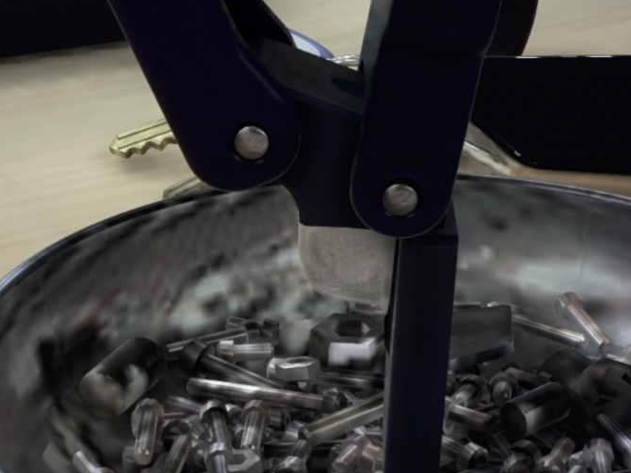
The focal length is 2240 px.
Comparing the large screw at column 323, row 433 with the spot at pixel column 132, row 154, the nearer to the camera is the large screw at column 323, row 433.
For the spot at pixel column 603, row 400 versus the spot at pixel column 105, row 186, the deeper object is the spot at pixel column 105, row 186.
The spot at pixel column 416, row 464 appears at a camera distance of 286 millimeters.
